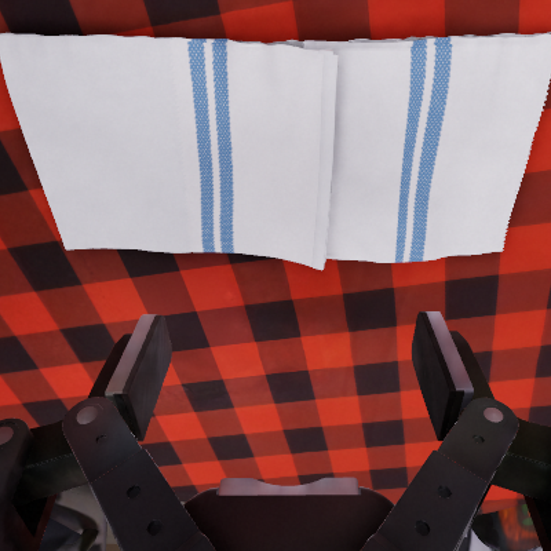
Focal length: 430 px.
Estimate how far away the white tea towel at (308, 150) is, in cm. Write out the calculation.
Physical size ≈ 31.2 cm
Edge pixels: (30, 151), (528, 150)
Size in pixels = sqrt((528 - 30)^2 + (151 - 150)^2) = 498 px
Distance = focal length * physical size / size in pixels = 430 * 31.2 / 498 = 26.9 cm
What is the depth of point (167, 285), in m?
0.345
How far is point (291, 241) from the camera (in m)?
0.296
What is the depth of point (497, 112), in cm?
25.8
